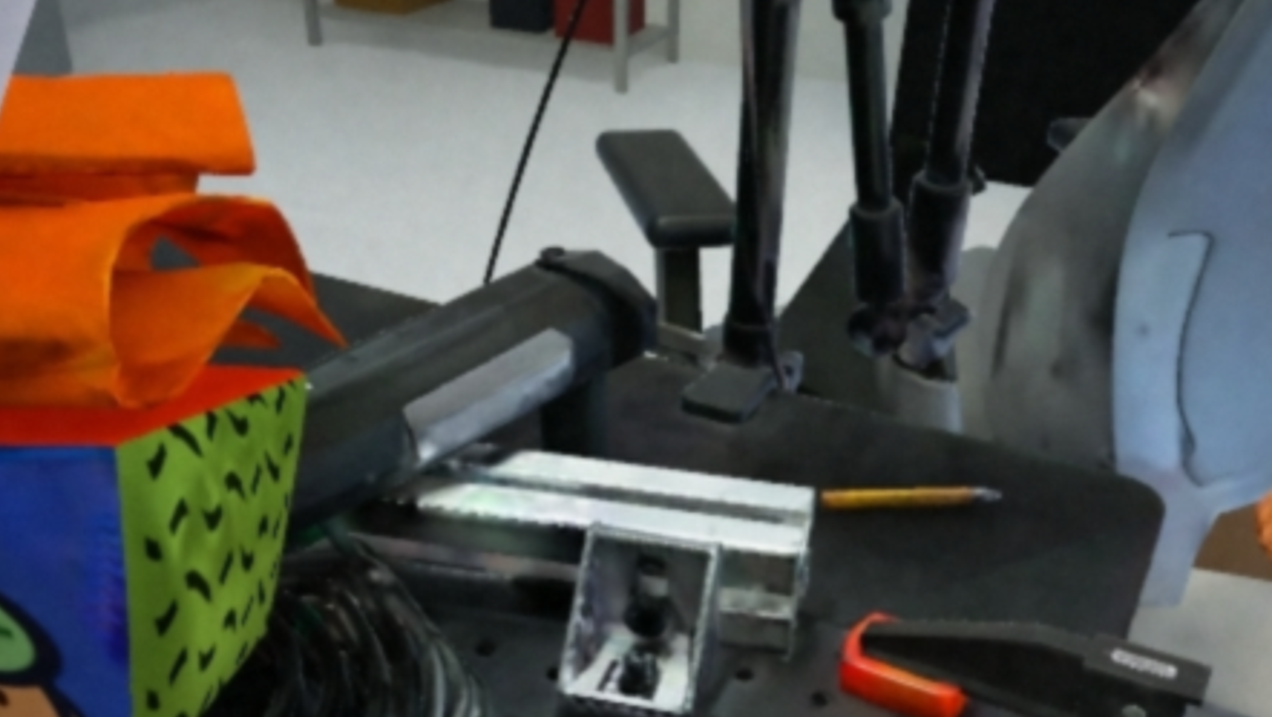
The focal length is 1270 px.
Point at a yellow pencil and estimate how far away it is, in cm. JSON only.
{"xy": [882, 502], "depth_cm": 48.8}
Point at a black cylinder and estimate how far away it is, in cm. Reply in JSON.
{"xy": [372, 410], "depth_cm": 37.6}
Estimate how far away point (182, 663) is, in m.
0.25
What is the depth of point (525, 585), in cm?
39.5
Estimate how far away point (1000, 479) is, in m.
0.52
